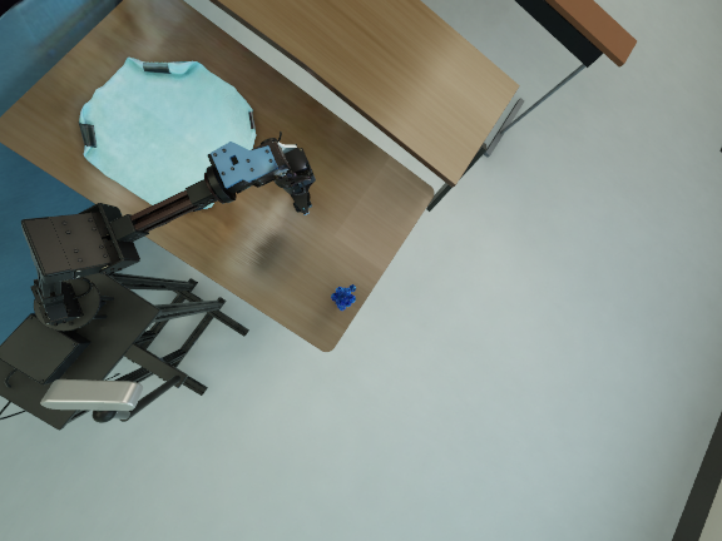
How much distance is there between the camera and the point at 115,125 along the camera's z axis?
62.6 cm

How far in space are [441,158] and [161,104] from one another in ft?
1.967

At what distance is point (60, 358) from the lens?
0.576 meters

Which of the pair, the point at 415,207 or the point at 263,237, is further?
the point at 415,207

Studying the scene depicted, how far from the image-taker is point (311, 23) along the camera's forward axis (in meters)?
0.599

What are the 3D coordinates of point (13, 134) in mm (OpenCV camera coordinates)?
(-674, -264, 590)

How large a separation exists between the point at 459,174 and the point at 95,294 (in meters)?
0.745

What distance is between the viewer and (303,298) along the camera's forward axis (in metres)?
0.683

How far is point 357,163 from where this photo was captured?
0.732 meters

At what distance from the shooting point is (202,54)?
676 millimetres

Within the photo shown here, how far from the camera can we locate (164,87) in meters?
0.651

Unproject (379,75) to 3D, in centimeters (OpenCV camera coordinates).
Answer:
(3.6, -39.1, 62.0)

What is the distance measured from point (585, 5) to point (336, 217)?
1.222 meters

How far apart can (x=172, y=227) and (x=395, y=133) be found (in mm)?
496

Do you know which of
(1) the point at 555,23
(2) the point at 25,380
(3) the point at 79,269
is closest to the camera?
(3) the point at 79,269

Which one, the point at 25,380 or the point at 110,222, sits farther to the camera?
the point at 25,380

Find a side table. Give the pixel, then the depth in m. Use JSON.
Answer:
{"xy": [588, 40], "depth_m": 1.105}

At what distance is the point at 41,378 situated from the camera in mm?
566
